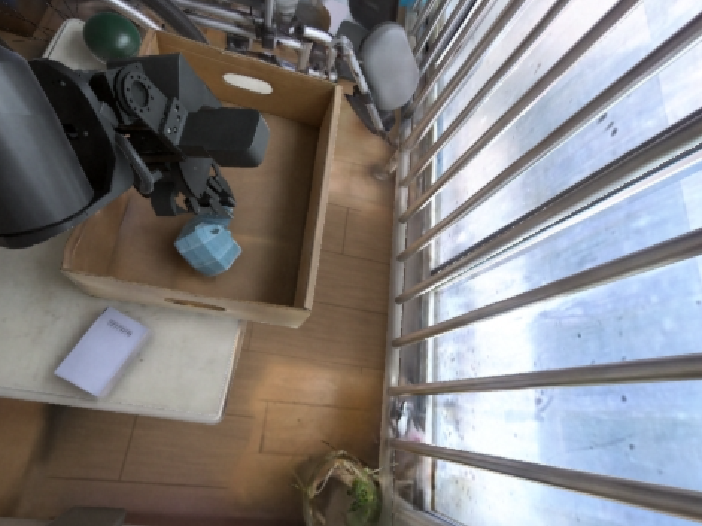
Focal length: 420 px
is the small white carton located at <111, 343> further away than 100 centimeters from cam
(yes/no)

No

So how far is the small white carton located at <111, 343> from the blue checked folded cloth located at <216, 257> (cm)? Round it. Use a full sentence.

In the real scene, the small white carton located at <111, 343> and the blue checked folded cloth located at <216, 257> are separated by 16 centimeters, point to point.

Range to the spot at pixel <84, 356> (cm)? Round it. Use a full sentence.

The estimated depth of the spot at pixel <84, 356> from the camera is 48 centimeters.

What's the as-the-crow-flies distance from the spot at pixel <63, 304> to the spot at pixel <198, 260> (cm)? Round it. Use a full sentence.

The direct distance between the spot at pixel <63, 304> and the spot at pixel <198, 260> works out to 17 centimeters.

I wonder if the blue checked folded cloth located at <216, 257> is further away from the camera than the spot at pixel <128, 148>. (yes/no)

Yes

